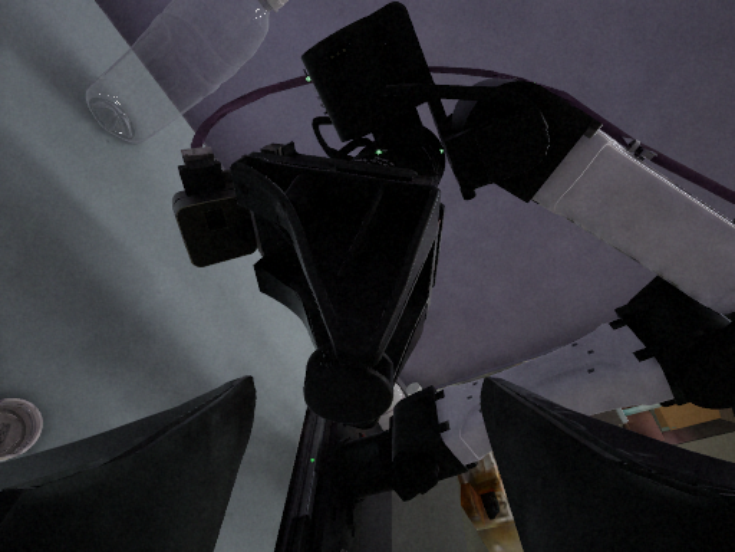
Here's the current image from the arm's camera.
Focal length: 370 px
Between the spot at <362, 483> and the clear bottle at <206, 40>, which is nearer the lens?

The clear bottle at <206, 40>

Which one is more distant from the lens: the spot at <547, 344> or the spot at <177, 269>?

The spot at <547, 344>

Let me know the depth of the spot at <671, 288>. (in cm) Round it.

33 cm

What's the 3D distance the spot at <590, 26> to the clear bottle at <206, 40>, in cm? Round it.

44 cm

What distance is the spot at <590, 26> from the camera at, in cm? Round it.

45 cm

